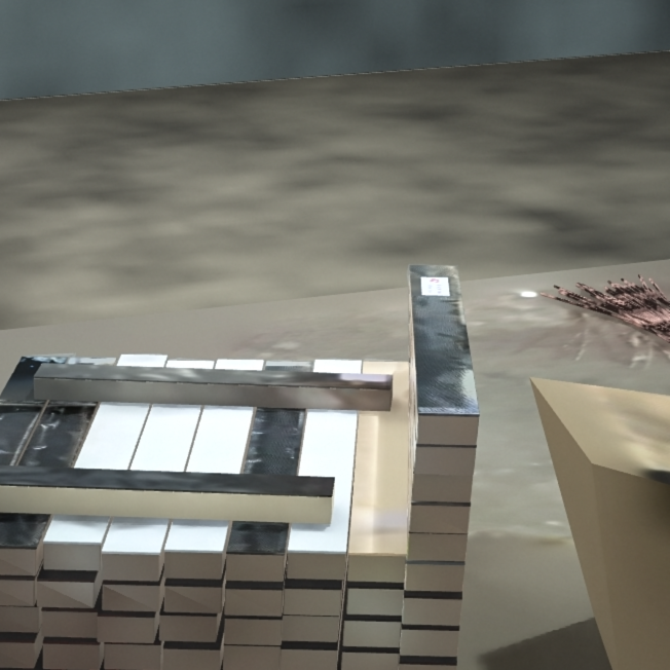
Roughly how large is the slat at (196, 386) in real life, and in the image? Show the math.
True span: about 32.2 cm
Edges: (33, 381), (392, 393)
Span in the image = sqrt((392 - 33)^2 + (393 - 381)^2) = 359 px
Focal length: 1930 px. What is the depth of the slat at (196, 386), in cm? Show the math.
Distance = focal length * true span / span in the image = 1930 * 32.2 / 359 = 173.1 cm
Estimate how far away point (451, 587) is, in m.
1.417
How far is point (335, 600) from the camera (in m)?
1.433
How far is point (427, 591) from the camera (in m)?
1.424
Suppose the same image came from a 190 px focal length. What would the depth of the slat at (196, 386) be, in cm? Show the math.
Distance = focal length * true span / span in the image = 190 * 32.2 / 359 = 17.0 cm
